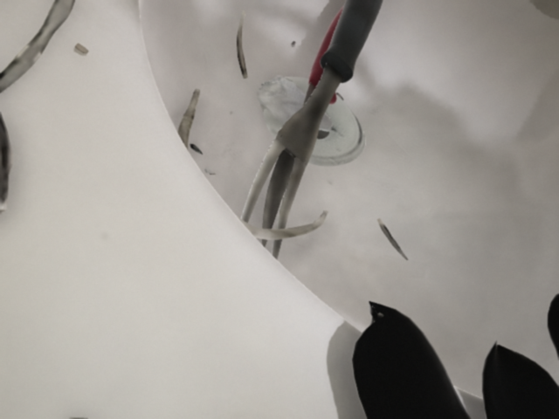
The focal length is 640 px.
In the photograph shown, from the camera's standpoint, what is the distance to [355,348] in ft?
0.477

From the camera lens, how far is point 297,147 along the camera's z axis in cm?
27.5

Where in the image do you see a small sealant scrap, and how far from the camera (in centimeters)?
(242, 18), 34.1 centimeters

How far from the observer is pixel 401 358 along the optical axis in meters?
0.146

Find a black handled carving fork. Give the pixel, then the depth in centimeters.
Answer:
(335, 59), 30.5 centimeters

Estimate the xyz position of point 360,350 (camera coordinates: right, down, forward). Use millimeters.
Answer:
(18, 32, 145)

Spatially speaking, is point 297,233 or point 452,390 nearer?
point 452,390

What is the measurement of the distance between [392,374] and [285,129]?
153 mm

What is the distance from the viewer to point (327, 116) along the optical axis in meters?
0.349

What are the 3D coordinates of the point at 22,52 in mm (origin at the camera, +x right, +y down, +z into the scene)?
(-65, -40, 163)

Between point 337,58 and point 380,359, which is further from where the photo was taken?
point 337,58

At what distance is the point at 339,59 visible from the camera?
1.004 ft

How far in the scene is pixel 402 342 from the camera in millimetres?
150

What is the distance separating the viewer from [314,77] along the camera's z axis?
31.9 cm

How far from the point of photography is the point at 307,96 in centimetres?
30.7

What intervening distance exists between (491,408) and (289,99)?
21.7 centimetres

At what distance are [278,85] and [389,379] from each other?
0.226m

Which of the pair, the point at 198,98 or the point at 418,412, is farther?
the point at 198,98

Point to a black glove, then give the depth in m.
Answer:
[418, 374], 0.144 m

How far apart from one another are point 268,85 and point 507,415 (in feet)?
0.743
